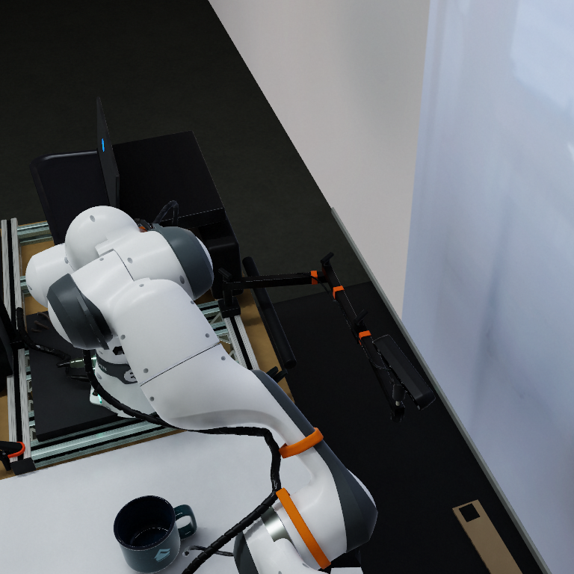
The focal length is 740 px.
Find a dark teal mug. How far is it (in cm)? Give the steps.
Pixel: (136, 531)
Opposite edges: (126, 562), (170, 504)
Apparent size = √((170 − 126)² + (562 − 504)²) = 73 px
Physical size ≈ 11.9 cm
Distance from the camera = focal length × physical size ÷ apparent size = 740 × 11.9 ÷ 73 = 120.6 cm
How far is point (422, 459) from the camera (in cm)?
236.7
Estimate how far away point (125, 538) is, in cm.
129.5
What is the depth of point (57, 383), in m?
1.509
